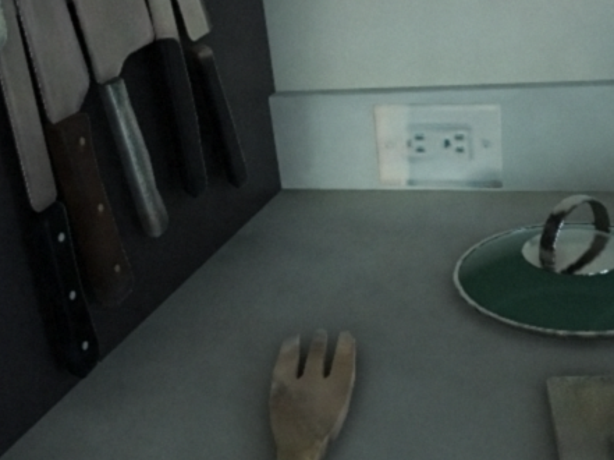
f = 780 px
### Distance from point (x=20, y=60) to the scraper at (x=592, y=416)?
roughly 36.8 centimeters

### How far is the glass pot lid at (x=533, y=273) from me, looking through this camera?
roughly 54.2 centimeters

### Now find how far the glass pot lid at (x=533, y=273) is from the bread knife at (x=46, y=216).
roughly 32.2 centimeters

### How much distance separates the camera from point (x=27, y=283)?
roughly 48.1 centimeters

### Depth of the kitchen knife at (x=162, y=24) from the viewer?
roughly 57.3 centimeters

